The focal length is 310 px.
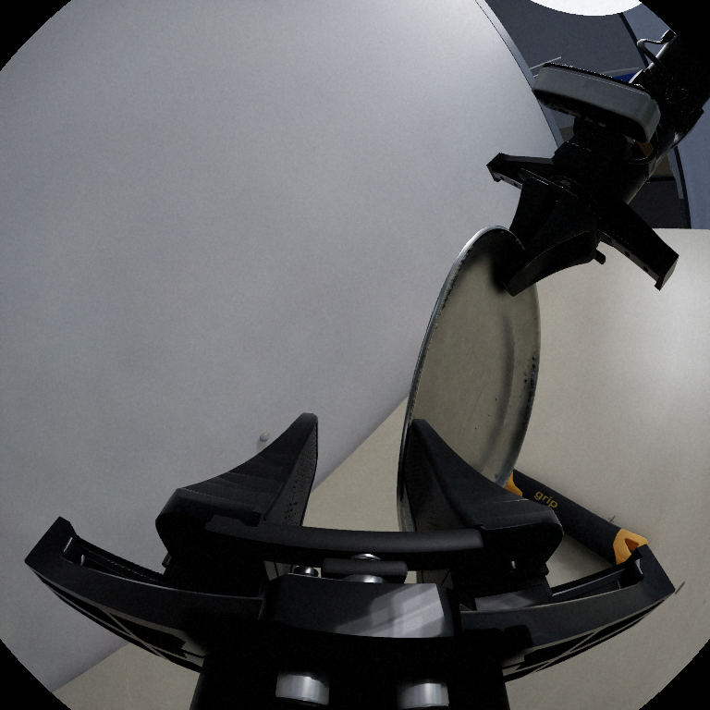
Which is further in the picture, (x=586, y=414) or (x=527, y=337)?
(x=586, y=414)

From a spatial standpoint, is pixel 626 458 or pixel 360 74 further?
pixel 360 74

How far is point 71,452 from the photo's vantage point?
0.861 ft

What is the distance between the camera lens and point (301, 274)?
1.319 feet

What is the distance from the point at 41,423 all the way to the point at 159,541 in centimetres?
22.9

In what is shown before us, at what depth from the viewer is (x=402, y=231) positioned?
48.0cm

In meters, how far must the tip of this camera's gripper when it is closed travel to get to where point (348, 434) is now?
0.368

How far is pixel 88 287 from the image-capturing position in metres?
0.261

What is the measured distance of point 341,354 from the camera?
1.479 feet

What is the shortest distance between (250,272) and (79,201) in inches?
9.67

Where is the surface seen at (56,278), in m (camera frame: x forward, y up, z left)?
(0.236, 0.088, 0.342)

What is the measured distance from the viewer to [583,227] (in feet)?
0.464

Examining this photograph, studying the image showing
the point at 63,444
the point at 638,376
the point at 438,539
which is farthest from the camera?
the point at 638,376

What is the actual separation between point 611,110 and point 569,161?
51 millimetres

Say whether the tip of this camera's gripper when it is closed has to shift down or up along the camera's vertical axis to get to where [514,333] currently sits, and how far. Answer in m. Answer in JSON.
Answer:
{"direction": "up", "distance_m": 0.049}

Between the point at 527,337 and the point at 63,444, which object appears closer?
the point at 527,337

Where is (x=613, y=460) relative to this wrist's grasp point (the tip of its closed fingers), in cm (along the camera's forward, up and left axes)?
(12.0, -8.1, -27.2)

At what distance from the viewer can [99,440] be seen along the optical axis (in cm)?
28.4

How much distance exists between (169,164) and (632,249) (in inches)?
17.97

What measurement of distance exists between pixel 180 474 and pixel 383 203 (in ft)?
1.612

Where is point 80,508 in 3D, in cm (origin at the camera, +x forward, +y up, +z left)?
(26.7, -20.5, 36.6)

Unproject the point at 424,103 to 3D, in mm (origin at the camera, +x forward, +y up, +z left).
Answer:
(471, 501, -139)

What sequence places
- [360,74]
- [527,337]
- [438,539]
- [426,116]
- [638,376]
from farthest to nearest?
[426,116] > [360,74] > [638,376] > [527,337] > [438,539]

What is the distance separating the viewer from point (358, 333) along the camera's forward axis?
0.461 meters

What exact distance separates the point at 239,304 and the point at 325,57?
1.461ft

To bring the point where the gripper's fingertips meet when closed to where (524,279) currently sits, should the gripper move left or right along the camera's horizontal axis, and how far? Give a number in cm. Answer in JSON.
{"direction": "right", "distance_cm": 10.7}

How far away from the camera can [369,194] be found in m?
0.438
